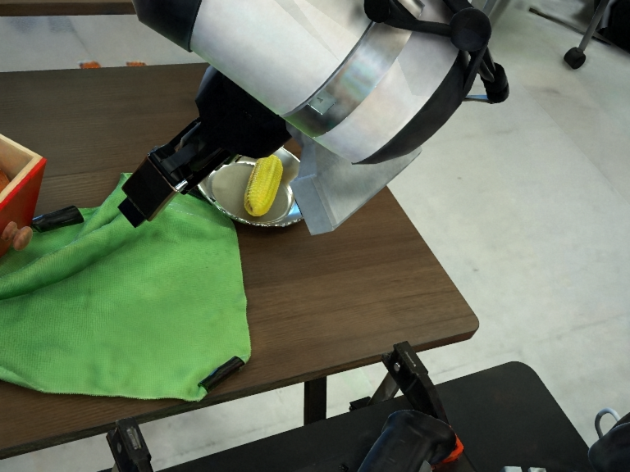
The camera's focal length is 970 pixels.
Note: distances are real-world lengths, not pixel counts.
Query: Distance of point (x=294, y=97) relative to point (x=337, y=394)? Don't use digits.
Result: one hundred thirty-nine centimetres
Query: So how far away from us is point (x=337, y=394) in this picture? Don't use digits.
Result: one hundred eighty-two centimetres
Query: Along the viewing direction, how far away is the yellow corn toy located at (x=263, y=178)? Don't use digits.
Result: one hundred three centimetres
